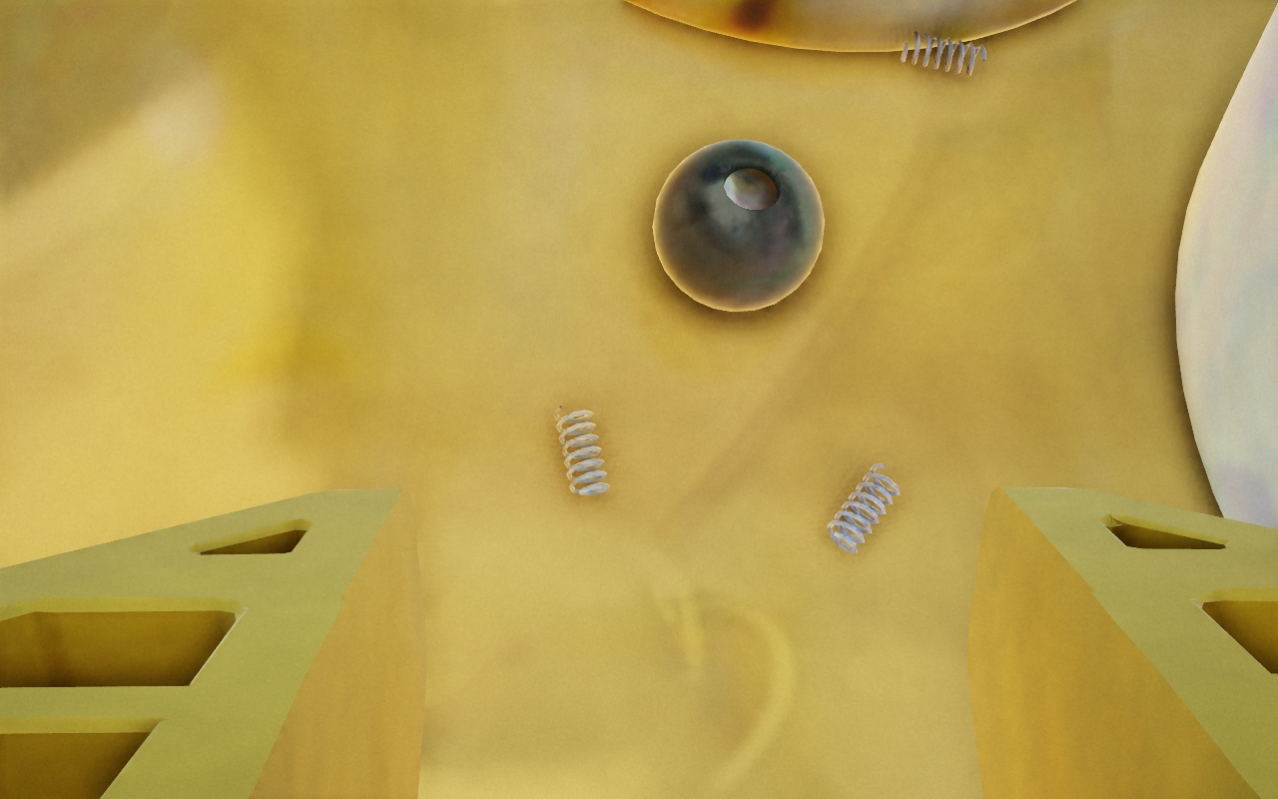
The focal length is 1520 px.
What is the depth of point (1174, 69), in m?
0.19
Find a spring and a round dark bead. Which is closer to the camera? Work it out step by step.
Spring: at (950, 56), depth ≈ 18.0 cm
Round dark bead: at (762, 231), depth ≈ 15.3 cm
Comparison: 15.3 < 18.0
Closer to the camera: round dark bead
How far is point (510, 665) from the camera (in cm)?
15.0
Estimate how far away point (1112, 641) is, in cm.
6.2
